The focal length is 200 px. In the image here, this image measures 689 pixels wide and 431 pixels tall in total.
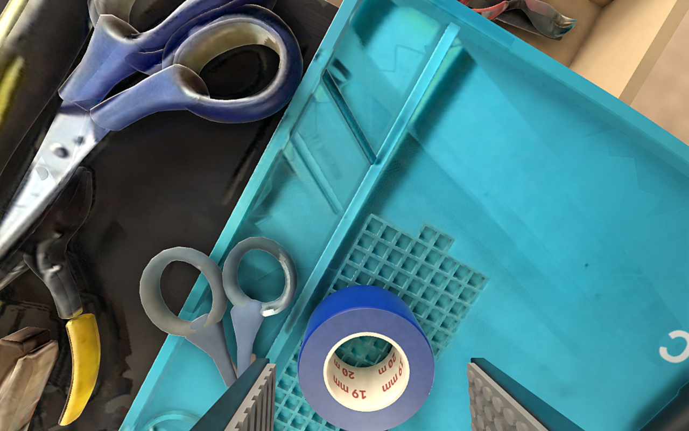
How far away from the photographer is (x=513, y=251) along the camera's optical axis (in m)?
0.095

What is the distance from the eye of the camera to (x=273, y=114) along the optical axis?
9.3cm

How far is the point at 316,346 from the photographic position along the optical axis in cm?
7.8

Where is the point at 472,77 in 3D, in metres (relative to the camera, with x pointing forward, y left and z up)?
(0.087, -0.055, 0.059)

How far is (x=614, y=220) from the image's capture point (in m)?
0.094

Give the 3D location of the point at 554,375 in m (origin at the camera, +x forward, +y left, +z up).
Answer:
(0.103, -0.107, -0.082)

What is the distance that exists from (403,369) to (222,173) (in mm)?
116

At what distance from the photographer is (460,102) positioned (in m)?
0.088

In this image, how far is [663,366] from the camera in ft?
0.347

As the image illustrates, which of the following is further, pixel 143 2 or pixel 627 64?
pixel 627 64

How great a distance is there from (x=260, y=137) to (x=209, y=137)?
24 mm

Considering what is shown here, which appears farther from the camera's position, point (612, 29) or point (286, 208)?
point (612, 29)

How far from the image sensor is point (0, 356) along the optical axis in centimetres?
8.4

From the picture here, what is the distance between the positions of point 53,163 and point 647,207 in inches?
10.19

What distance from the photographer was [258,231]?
3.70 inches

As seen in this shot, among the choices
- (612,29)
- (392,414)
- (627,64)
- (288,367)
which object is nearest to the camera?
(392,414)

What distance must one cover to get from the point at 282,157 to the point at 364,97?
4.4 centimetres
